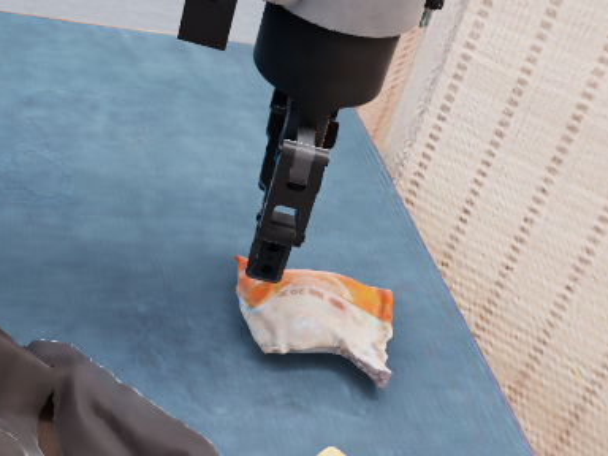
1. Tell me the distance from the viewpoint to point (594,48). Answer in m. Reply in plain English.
That's 0.800 m.
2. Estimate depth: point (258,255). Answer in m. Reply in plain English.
Looks like 0.588 m.
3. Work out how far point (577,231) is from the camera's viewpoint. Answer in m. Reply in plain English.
It's about 0.833 m away.
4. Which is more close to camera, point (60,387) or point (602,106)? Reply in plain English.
It's point (60,387).
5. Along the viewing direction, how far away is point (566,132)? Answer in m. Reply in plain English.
About 0.830 m.
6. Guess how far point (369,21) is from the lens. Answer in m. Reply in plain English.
I'd estimate 0.516 m.
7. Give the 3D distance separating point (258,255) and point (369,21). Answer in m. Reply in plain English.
Straight line: 0.151 m.
